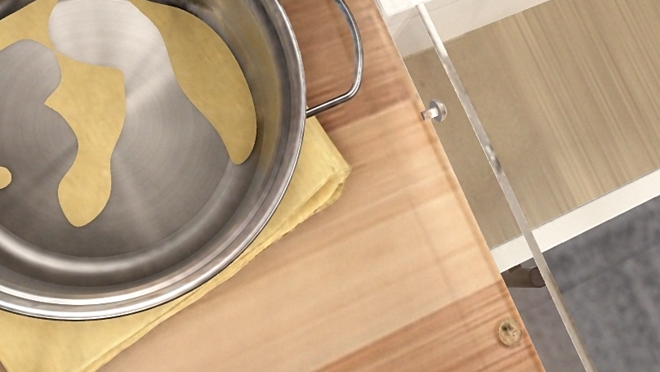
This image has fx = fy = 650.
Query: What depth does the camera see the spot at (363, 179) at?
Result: Seen from the camera, the spot at (363, 179) lies at a depth of 19.2cm.
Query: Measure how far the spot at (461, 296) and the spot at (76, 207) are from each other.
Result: The direct distance between the spot at (461, 296) and the spot at (76, 207) works out to 11.0cm.
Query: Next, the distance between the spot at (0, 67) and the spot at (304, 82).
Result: The distance of the spot at (0, 67) from the spot at (304, 82) is about 8.3cm.
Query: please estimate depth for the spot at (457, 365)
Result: The distance from the camera to the spot at (457, 365) is 18.9cm.
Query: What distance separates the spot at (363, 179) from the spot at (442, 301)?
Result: In the real scene, the spot at (363, 179) and the spot at (442, 301) are separated by 4.2cm, point to point.
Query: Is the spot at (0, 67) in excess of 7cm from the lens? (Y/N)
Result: Y.
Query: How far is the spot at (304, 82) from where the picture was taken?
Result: Relative to the camera, the spot at (304, 82) sits at a depth of 15.3cm.
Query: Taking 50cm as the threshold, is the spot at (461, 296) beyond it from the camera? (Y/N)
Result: N.
